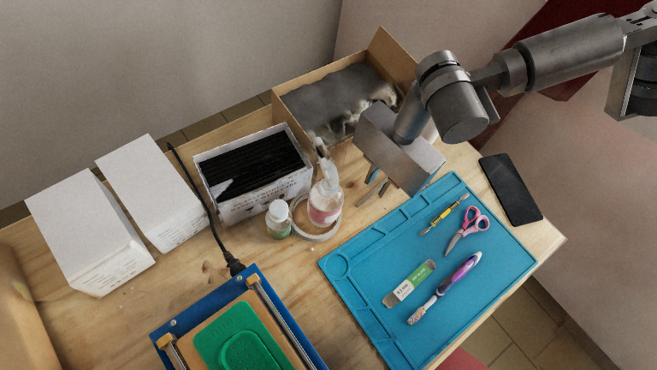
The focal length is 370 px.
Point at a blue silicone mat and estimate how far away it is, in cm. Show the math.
Position in the image: (401, 247)
Endpoints: (391, 210), (470, 324)
Size in the image = √((470 − 391)² + (324 − 210)²) = 139 px
True size ≈ 24.2 cm
Distance = focal length × true size / size in the image = 370 × 24.2 / 139 = 64.4 cm
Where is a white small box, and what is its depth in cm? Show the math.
Position in the image: (149, 182)
Endpoints: (123, 145), (186, 239)
Size in the image = √((186 − 123)² + (239 − 145)²) = 113 px
True size ≈ 18.9 cm
Distance = focal length × true size / size in the image = 370 × 18.9 / 113 = 61.9 cm
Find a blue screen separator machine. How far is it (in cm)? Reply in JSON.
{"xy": [253, 282], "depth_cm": 51.1}
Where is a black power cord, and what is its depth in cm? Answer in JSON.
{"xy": [180, 162], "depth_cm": 70.3}
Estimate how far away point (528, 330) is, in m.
1.471
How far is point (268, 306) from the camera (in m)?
0.503
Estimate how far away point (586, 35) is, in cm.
38.0
